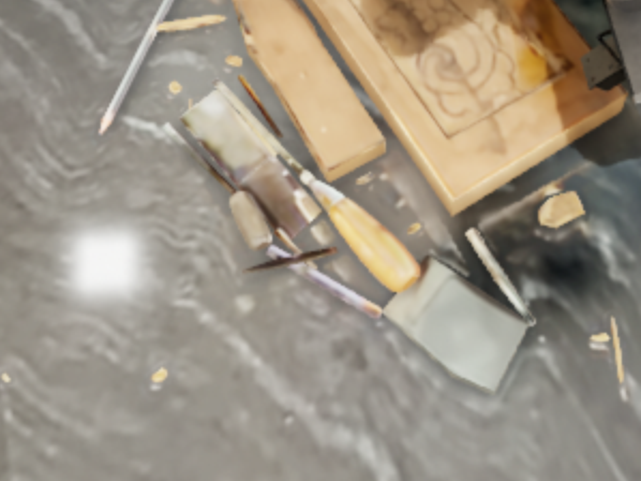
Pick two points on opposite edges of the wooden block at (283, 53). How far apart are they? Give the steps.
Actual span ~ 5.6 cm
Endpoints: (259, 69), (316, 33)
Apparent span = sqrt((316 - 259)**2 + (69 - 33)**2) = 67 px
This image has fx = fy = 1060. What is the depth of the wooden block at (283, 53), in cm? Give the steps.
Depth = focal length * actual span / apparent span = 1060 * 5.6 / 67 = 88.6 cm
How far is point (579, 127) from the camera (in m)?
0.862
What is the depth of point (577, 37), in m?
0.882
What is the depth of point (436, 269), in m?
0.825
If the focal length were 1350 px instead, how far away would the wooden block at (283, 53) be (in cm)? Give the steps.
Depth = focal length * actual span / apparent span = 1350 * 5.6 / 67 = 112.8 cm
